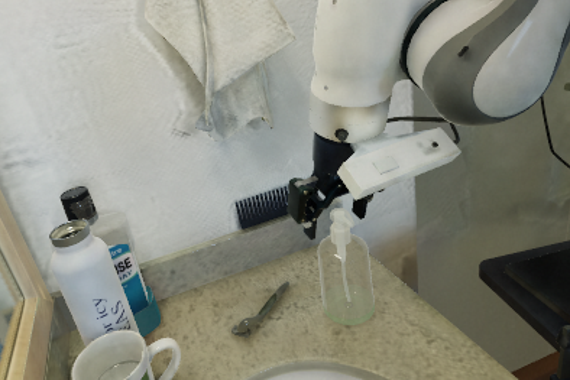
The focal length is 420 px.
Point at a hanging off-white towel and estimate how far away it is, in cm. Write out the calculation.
Location: (240, 19)
Endpoints: (183, 58), (281, 13)
Span in the image = √((281 - 183)² + (58 - 13)²) = 108 px
Physical span ≈ 14.5 cm
Distance = focal length · physical span / span in the image = 420 · 14.5 / 108 = 56.4 cm
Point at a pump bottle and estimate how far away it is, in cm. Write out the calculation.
Location: (336, 291)
Endpoints: (319, 269), (370, 263)
Span in the image = √((370 - 319)² + (269 - 263)²) = 51 px
Physical span ≈ 7.1 cm
Distance = focal length · physical span / span in the image = 420 · 7.1 / 51 = 58.5 cm
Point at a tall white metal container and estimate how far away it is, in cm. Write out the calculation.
Location: (84, 296)
Endpoints: (66, 222), (107, 333)
Span in the image = √((107 - 66)² + (333 - 222)²) = 118 px
Physical span ≈ 15.8 cm
Distance = focal length · physical span / span in the image = 420 · 15.8 / 118 = 56.2 cm
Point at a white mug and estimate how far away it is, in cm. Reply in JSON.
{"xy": [97, 361], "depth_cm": 54.6}
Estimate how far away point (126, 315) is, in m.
0.58
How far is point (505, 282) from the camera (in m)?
0.64
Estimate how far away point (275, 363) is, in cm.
58.7
